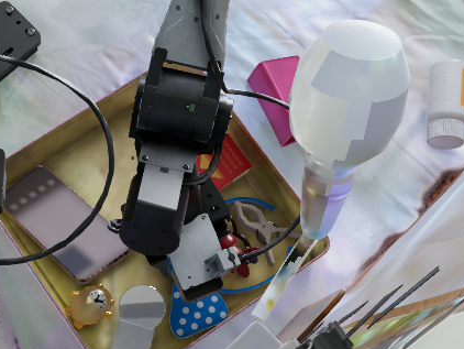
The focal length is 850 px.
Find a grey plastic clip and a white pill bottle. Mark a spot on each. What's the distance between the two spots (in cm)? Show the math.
Grey plastic clip: pixel (262, 233), depth ≈ 99.0 cm
White pill bottle: pixel (442, 102), depth ≈ 101.3 cm
Gap across the image ≈ 26.8 cm
Depth gap = 101.3 − 99.0 = 2.3 cm
Straight-line distance = √(gap across the image² + depth gap²) = √(26.8² + 2.3²) = 26.9 cm
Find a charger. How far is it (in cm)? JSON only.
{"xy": [144, 316], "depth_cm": 96.9}
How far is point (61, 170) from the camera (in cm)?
101.6
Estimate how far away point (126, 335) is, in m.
0.95
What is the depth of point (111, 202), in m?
1.01
